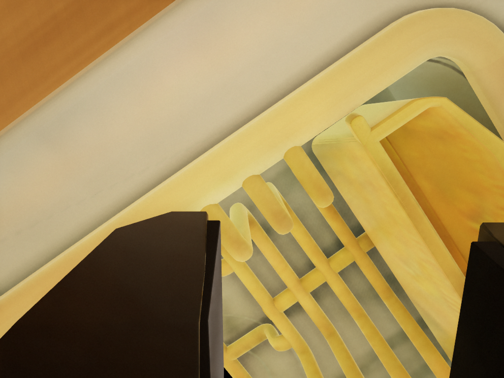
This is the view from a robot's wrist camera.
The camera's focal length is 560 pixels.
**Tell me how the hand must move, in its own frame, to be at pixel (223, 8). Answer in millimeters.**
left 16 millimeters / up 36 millimeters / forward 27 millimeters

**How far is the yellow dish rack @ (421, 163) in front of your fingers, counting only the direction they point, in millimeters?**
47 millimeters

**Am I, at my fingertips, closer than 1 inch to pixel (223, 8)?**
no

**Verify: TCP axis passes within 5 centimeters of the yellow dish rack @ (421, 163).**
yes

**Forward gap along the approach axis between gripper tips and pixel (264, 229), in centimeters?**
7.3 centimeters

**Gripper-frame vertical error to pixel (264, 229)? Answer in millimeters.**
down 25 millimeters

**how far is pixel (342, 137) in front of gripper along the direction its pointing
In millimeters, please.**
31 millimeters

